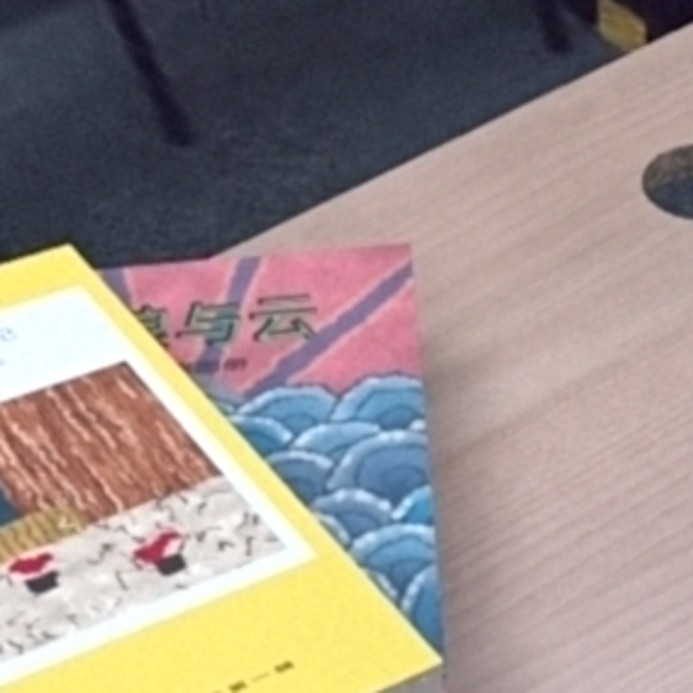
Give the depth of the surface at (69, 398) relative to the camera.
About 50.5 centimeters.
Checking: how far is the yellow book at (52, 572) from my camera right now?
About 44.5 centimeters.
Find the depth of the surface at (264, 452).
About 52.9 centimeters.
Please report the distance between the lens and the surface at (672, 115).
About 71.4 centimeters.
Does the surface at (645, 152) or the surface at (54, 257) sit farther from the camera?
The surface at (645, 152).
how much behind the surface at (362, 340) is the surface at (59, 54)
About 145.7 centimeters.
